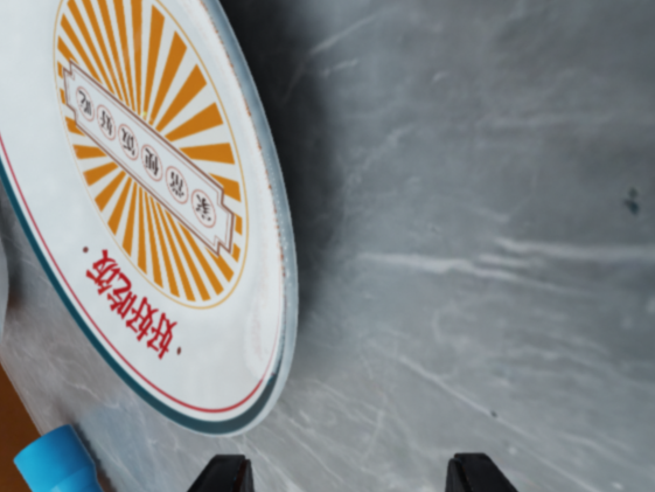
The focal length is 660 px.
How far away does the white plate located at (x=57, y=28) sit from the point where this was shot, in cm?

21.3 cm

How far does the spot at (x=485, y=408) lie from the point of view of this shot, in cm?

14.6 cm

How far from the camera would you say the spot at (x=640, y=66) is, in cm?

9.5 cm

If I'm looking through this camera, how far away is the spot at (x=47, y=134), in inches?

9.7 in

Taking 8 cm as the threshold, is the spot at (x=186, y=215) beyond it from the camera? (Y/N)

Y

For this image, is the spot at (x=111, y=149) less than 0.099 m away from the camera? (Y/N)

N

